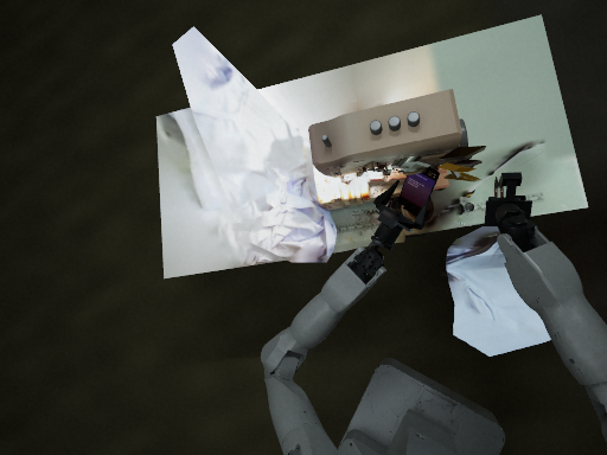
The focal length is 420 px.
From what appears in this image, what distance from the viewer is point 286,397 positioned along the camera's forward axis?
3.600ft

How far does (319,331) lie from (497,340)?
52.0 centimetres

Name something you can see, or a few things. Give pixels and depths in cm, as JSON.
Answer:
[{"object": "white fabric", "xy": [282, 232], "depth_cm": 125.4}, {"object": "sewing machine", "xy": [385, 132], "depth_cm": 90.9}]

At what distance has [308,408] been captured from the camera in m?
1.07

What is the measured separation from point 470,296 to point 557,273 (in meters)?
0.41

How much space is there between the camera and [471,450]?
147.9 cm

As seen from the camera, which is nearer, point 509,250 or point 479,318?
point 509,250

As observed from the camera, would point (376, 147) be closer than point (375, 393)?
Yes

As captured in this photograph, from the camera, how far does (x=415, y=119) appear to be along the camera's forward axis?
2.848 feet

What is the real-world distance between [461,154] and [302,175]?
48.6 cm

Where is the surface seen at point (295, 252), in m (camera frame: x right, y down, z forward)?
(-0.023, 0.076, 1.237)

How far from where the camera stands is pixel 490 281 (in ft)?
4.07

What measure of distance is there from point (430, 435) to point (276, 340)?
2.055ft

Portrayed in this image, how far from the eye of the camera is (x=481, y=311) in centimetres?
122.3

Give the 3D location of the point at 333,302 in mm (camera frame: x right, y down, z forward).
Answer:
(81, 202, 1116)

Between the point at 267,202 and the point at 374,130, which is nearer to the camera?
the point at 374,130

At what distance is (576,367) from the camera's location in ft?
2.67

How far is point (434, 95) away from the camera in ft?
2.93
